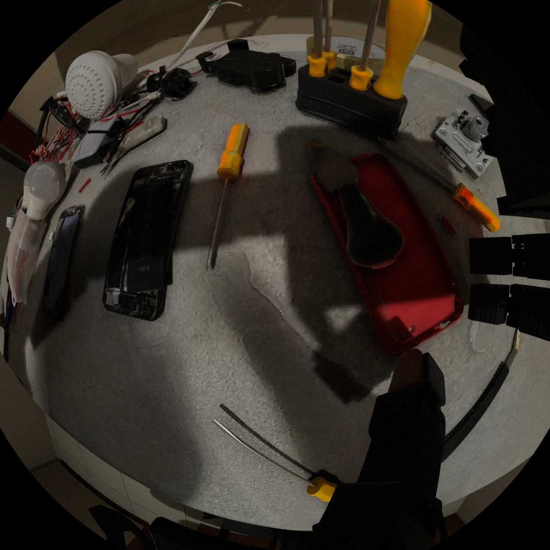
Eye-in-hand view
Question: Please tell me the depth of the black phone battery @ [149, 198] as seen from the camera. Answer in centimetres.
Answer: approximately 15.1cm

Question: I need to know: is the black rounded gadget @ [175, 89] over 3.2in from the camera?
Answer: yep

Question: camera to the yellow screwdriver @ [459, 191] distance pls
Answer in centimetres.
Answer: approximately 12.2cm

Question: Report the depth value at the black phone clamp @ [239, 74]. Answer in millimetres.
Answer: approximately 166mm

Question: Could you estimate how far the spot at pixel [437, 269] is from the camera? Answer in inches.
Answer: approximately 5.0in

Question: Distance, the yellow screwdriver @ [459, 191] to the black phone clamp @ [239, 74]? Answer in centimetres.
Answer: approximately 25.0cm

